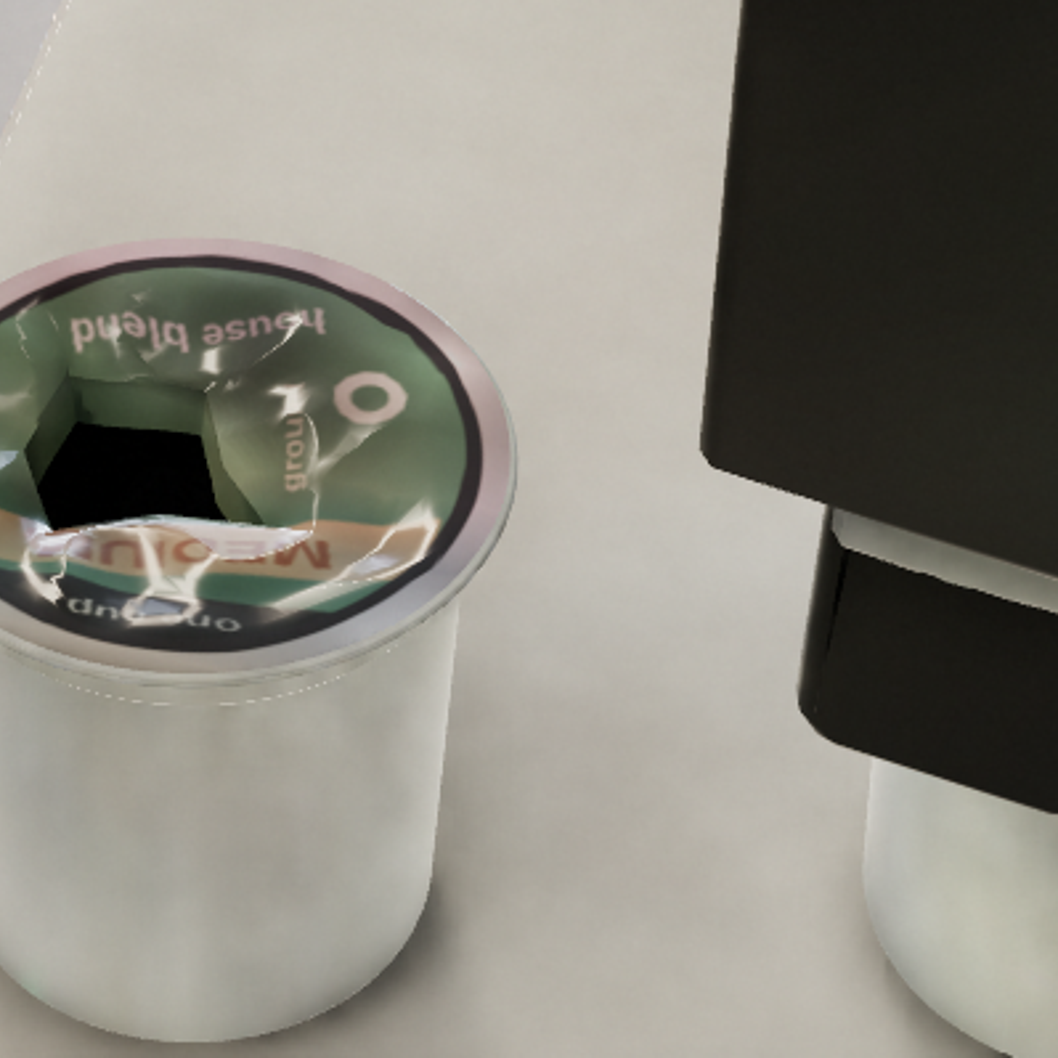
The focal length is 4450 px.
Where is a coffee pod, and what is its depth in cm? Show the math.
Location: (149, 420)
Endpoints: (142, 241), (320, 1012)
Apparent size = √((320 − 142)² + (1012 − 241)²) = 791 px
Physical size ≈ 6.0 cm
Depth = focal length × physical size ÷ apparent size = 4450 × 6.0 ÷ 791 = 33.8 cm
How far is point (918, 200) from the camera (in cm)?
22.6
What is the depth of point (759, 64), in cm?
22.2
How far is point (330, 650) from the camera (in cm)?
30.8
